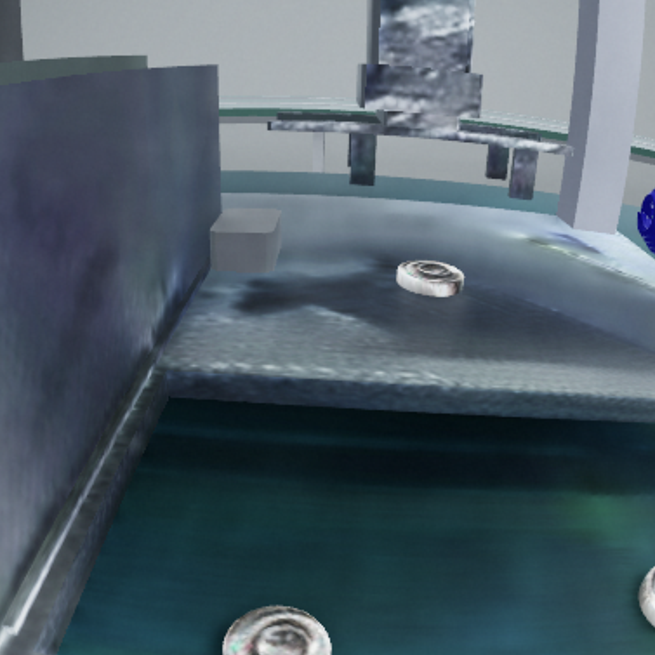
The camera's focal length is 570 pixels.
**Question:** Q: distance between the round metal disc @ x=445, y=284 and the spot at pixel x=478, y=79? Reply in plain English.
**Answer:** That's roughly 15.3 cm.

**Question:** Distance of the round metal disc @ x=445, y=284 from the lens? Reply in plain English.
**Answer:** The camera is 28.1 cm from the round metal disc @ x=445, y=284.

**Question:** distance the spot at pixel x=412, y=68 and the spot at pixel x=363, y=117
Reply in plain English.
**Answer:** ~7.7 cm

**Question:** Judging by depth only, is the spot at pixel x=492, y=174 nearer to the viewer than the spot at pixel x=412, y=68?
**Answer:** No

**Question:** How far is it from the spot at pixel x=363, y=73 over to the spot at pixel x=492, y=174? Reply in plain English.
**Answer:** My estimate is 14.2 cm.

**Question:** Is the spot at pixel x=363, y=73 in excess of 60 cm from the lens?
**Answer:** No

